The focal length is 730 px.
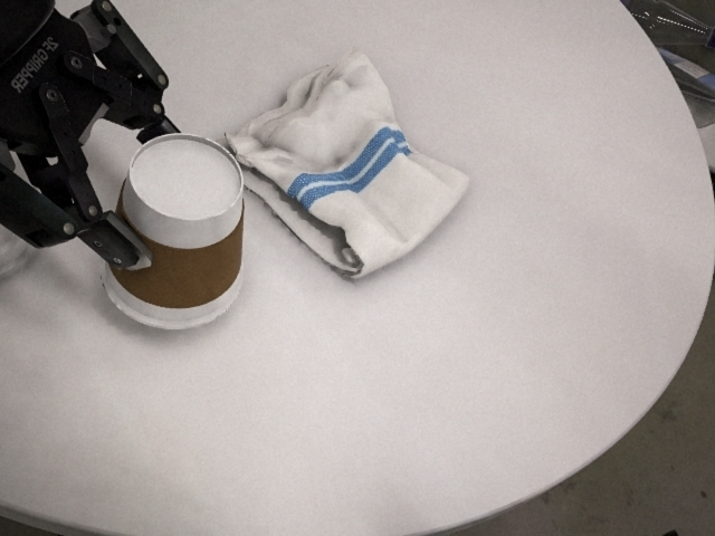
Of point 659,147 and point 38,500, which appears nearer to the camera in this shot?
point 38,500

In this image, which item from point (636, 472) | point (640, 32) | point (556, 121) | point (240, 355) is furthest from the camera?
point (636, 472)

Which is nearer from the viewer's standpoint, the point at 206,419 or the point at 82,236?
the point at 82,236

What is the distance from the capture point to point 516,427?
50.4 centimetres

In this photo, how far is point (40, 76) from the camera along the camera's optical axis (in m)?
0.347

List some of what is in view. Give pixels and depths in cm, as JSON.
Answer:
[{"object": "paper cup", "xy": [198, 223], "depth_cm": 37.1}]

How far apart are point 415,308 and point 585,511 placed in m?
0.976

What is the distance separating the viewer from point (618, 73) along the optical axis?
0.782 metres

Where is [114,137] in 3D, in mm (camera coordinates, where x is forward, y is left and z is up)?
(541, 182, 98)

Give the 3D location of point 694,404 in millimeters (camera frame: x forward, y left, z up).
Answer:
(1546, -710, -289)

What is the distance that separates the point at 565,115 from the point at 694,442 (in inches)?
41.10

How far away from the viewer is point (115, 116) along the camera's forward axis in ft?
1.314

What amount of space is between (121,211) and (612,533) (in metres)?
1.222

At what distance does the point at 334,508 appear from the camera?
436 millimetres

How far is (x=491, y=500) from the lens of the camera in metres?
0.468

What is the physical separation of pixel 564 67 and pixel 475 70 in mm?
112

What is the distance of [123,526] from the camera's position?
39.6 centimetres

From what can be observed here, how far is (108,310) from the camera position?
463 mm
